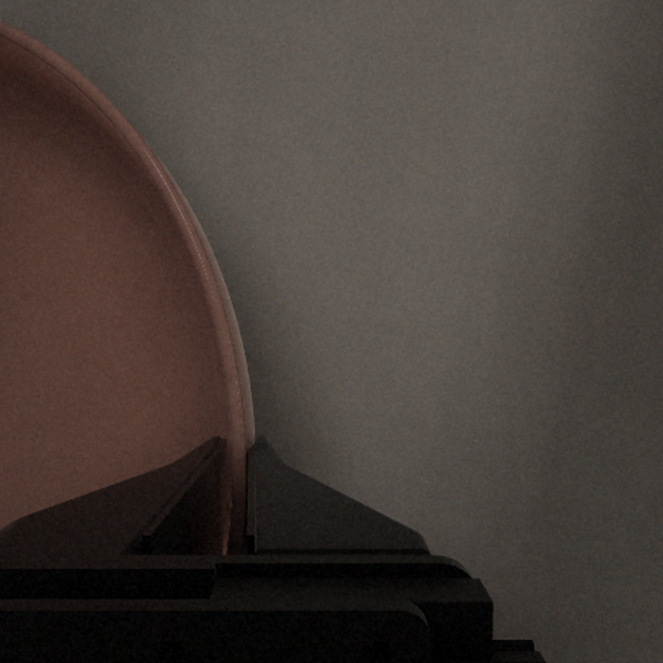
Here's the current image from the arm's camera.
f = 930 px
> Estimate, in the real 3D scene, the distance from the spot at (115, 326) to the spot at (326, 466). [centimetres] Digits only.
6.5
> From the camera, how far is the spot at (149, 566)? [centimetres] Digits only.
10.1
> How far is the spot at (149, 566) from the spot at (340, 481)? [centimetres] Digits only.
13.3
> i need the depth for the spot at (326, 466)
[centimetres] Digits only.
23.3
